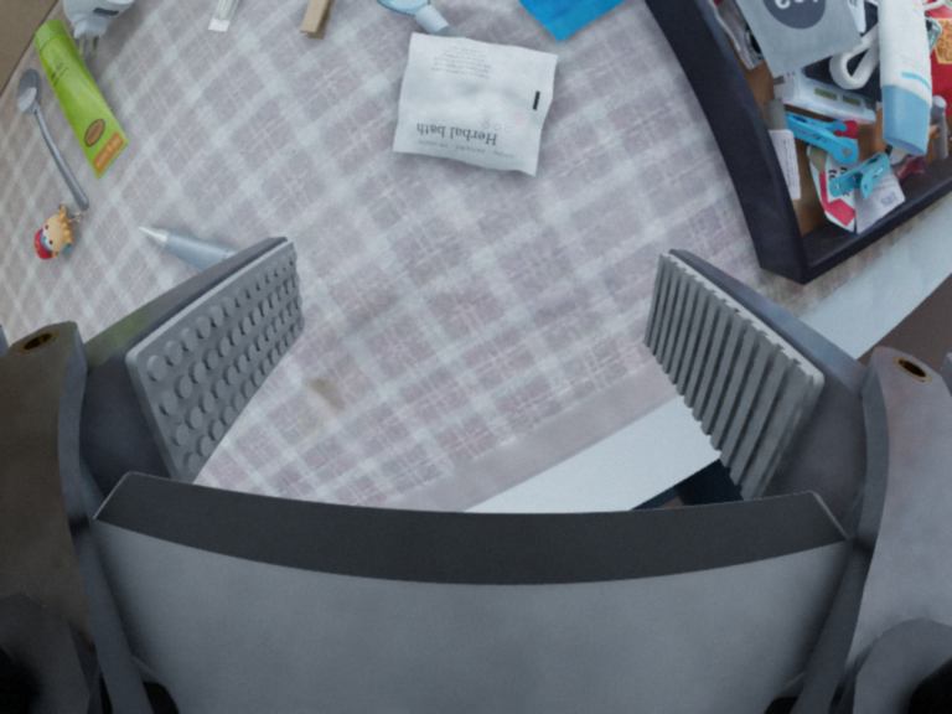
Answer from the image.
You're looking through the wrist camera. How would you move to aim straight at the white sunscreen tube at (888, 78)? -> right: 0.217 metres, then up: 0.102 metres
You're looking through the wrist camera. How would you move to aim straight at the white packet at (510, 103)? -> right: 0.016 metres, then up: 0.051 metres
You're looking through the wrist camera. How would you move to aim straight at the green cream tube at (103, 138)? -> left: 0.268 metres, then up: 0.071 metres
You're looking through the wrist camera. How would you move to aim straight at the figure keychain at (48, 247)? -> left: 0.330 metres, then up: 0.002 metres
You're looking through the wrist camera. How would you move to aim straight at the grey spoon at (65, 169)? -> left: 0.318 metres, then up: 0.058 metres
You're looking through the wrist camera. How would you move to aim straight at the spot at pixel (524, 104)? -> right: 0.024 metres, then up: 0.051 metres
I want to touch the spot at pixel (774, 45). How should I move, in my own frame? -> right: 0.149 metres, then up: 0.101 metres, then forward: 0.106 metres
